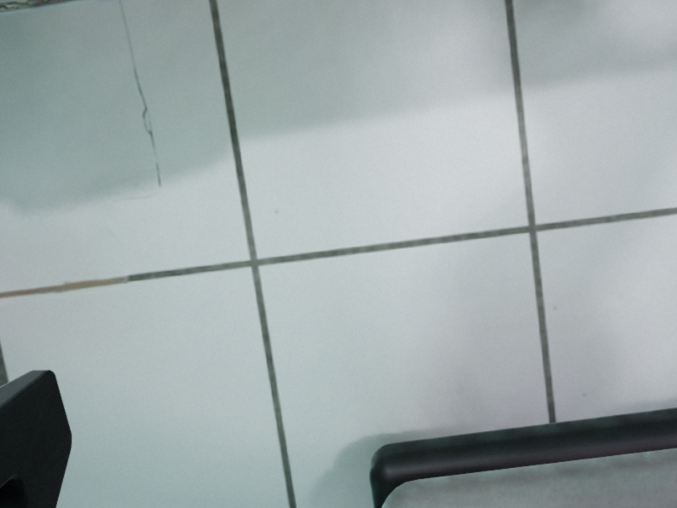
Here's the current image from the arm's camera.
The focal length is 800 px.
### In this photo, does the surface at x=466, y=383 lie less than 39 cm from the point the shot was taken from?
no

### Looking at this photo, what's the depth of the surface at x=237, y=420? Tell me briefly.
Somewhere near 87 cm.

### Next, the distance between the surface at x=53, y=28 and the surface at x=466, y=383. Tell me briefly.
Approximately 56 cm.

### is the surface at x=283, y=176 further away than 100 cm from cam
no

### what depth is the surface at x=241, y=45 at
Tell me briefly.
Approximately 81 cm.

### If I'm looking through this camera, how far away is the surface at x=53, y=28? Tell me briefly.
Roughly 82 cm from the viewpoint.

